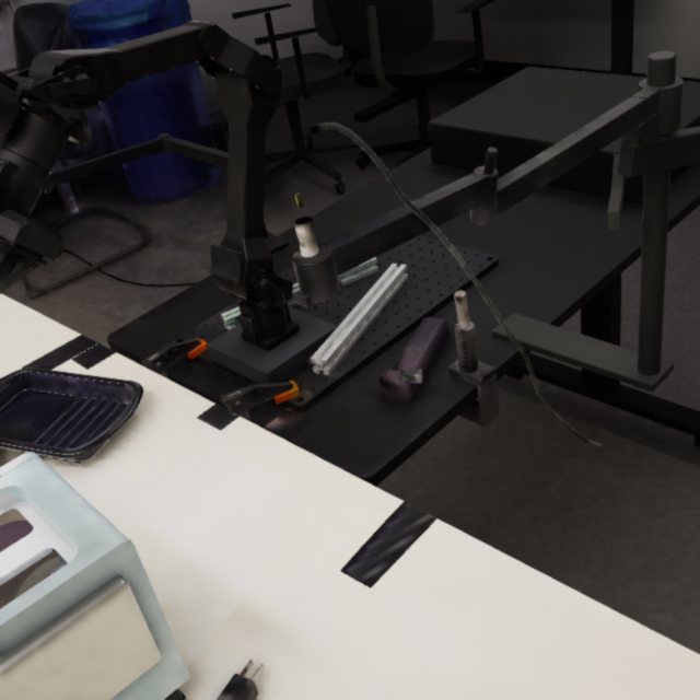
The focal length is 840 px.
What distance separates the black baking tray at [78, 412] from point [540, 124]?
~1010 millimetres
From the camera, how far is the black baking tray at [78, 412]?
~1141 millimetres
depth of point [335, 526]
~891 millimetres
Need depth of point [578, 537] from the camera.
~1838 millimetres
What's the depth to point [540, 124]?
~1609 millimetres
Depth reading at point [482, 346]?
~1197 millimetres
